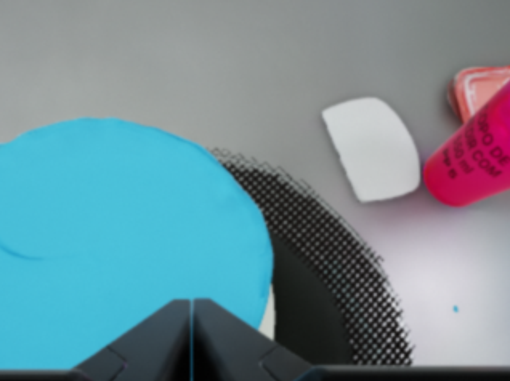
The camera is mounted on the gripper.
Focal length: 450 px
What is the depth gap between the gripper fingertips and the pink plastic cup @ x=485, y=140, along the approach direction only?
27.6 centimeters
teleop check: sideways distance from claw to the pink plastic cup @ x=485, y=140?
right by 23.7 centimeters
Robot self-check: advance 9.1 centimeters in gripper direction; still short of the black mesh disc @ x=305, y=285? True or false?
true
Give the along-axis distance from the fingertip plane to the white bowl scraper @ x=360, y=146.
36.1 centimeters
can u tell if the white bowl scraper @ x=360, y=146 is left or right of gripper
right
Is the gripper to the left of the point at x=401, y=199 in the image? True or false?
true
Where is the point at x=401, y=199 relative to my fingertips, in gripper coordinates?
right by 20.7 centimeters; down by 3.7 centimeters; forward by 34.0 centimeters
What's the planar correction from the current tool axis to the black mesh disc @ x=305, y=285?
right by 7.6 centimeters; down by 6.5 centimeters
